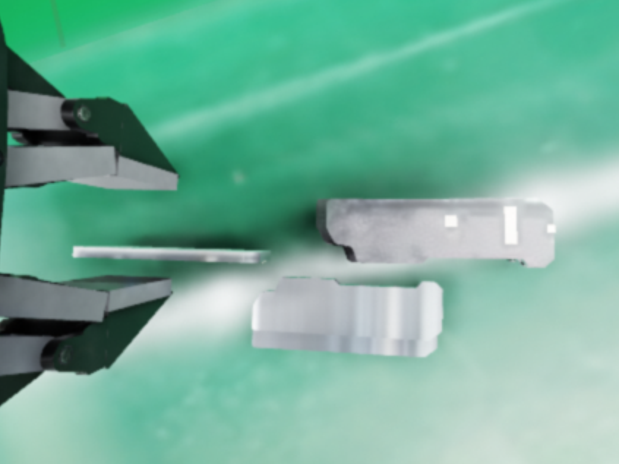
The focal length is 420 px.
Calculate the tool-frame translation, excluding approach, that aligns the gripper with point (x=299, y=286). 60mm right, 20mm down
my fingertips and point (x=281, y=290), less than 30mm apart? no
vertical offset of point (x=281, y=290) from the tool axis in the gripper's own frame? 21mm down
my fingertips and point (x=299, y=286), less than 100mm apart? yes
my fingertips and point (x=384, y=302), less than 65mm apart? no
